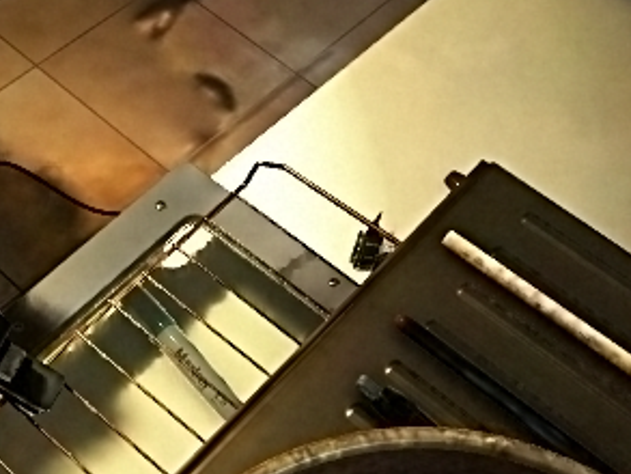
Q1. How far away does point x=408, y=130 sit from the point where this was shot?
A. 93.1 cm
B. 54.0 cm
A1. A. 93.1 cm

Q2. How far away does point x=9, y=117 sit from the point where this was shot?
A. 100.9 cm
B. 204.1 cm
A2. B. 204.1 cm

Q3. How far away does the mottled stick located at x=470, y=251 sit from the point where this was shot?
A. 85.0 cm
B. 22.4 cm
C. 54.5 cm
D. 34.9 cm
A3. C. 54.5 cm

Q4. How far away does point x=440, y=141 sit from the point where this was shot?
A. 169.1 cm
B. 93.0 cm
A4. B. 93.0 cm

